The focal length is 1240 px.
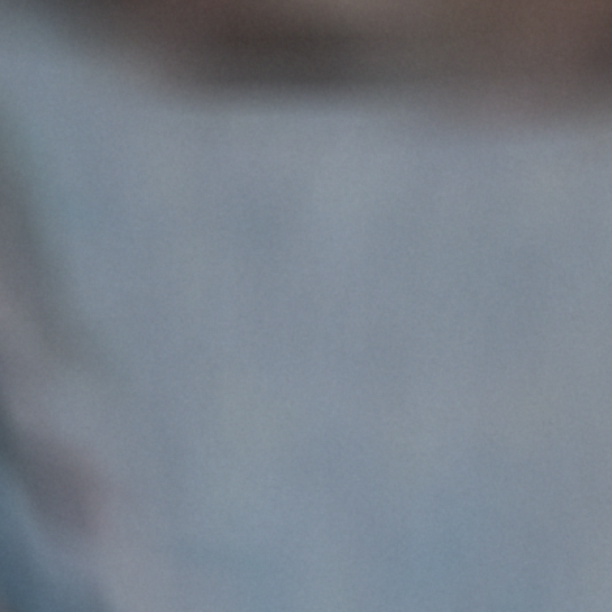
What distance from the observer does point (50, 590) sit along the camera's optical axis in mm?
85

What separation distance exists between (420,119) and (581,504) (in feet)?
0.085

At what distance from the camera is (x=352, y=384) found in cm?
6.7

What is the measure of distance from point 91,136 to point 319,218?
1.2cm

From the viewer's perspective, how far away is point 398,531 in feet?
0.234

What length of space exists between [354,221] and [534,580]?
0.026 meters

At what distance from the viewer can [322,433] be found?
69 mm

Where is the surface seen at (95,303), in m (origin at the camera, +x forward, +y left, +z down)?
(0.069, 0.012, 0.000)

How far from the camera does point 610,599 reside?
0.250 ft

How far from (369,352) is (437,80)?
0.015 metres

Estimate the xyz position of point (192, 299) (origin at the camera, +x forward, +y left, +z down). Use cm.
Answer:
(6.6, 0.6, 0.0)

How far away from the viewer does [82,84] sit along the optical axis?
0.063 metres

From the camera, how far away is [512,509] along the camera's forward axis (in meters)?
0.071

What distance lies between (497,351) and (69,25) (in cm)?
2.7

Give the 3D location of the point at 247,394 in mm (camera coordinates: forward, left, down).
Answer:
(68, 3, 5)

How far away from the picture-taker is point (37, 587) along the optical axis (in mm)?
86

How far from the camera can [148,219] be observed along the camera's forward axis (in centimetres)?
6.5
